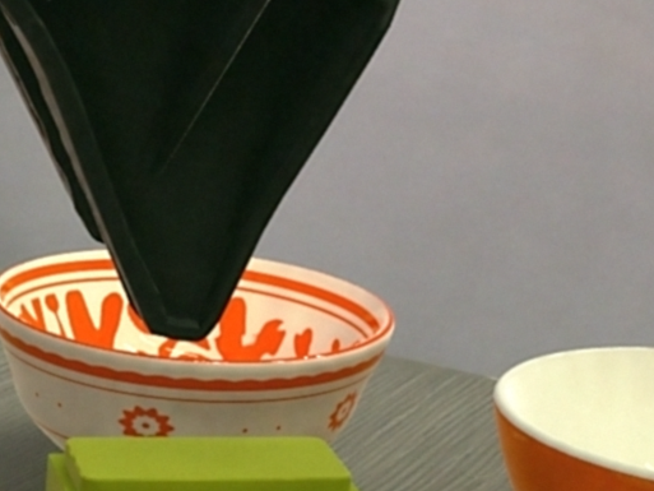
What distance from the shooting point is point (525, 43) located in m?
0.845

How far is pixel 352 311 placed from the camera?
27.01 inches

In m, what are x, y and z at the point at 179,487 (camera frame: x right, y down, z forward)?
(-0.031, 0.050, 0.483)

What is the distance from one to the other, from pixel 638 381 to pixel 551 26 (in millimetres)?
217

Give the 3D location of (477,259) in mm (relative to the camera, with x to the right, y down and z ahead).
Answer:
(56, 5, 868)

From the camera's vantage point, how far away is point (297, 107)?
1.317ft

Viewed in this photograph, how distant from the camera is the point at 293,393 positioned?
0.618m

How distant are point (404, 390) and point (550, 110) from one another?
12.5cm

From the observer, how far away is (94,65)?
0.389 m

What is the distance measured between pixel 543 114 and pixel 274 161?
1.482 feet

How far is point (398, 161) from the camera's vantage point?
87.4 cm

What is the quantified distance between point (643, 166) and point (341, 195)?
0.121 metres

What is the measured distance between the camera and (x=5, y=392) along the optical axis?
2.473ft

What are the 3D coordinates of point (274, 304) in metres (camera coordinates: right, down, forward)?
(-0.016, 0.018, 0.706)

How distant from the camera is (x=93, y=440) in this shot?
0.501 metres

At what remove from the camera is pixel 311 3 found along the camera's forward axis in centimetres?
39.9

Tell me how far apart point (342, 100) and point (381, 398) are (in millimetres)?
398
